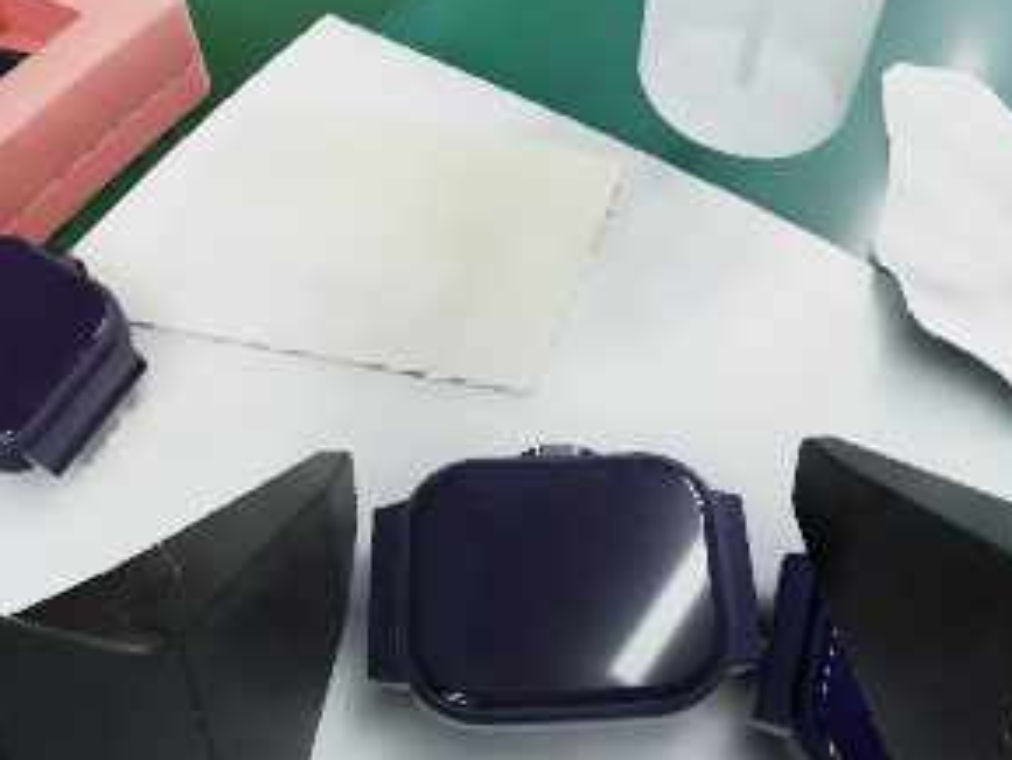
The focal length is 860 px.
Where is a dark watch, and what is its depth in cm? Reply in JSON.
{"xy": [562, 642], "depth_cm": 11.9}
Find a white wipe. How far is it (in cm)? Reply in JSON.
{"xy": [989, 274], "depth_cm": 17.3}
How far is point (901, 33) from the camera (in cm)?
23.2
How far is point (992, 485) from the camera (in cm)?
14.4
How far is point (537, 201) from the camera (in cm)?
18.5
